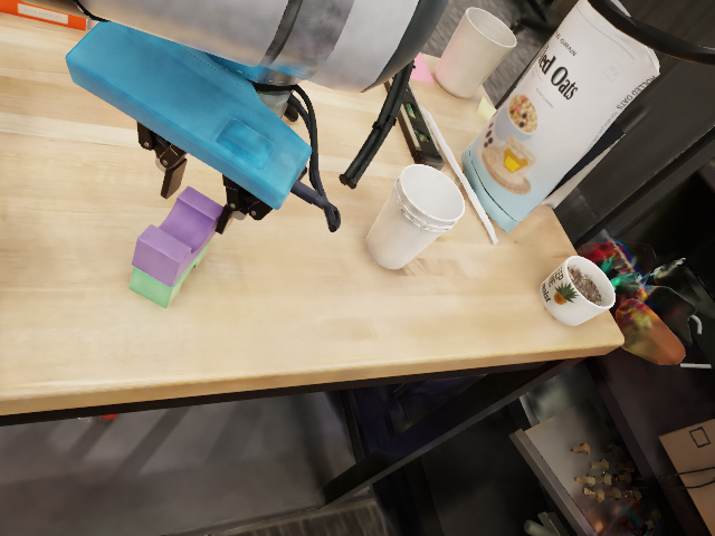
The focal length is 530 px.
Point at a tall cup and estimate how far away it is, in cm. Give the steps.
Position in the image: (459, 64)
Edge pixels: (447, 92), (497, 17)
Apparent size = √((497 - 447)² + (92 - 17)²) = 90 px
Physical size ≈ 14.7 cm
Distance = focal length · physical size / apparent size = 530 · 14.7 / 90 = 86.6 cm
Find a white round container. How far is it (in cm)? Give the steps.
Position in the image: (553, 288)
Edge pixels: (556, 270), (597, 314)
Apparent size = √((597 - 556)² + (314 - 270)²) = 60 px
Physical size ≈ 7.5 cm
Distance = focal length · physical size / apparent size = 530 · 7.5 / 60 = 66.2 cm
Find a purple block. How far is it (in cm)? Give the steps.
Position in the image: (193, 220)
Edge pixels: (145, 273), (207, 197)
Apparent size = √((207 - 145)² + (273 - 197)²) = 98 px
Physical size ≈ 8.3 cm
Distance = focal length · physical size / apparent size = 530 · 8.3 / 98 = 44.9 cm
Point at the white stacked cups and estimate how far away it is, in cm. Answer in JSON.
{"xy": [400, 230], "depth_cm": 56.7}
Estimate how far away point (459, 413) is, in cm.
96.4
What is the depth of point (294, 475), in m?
1.480
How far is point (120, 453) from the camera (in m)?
1.315
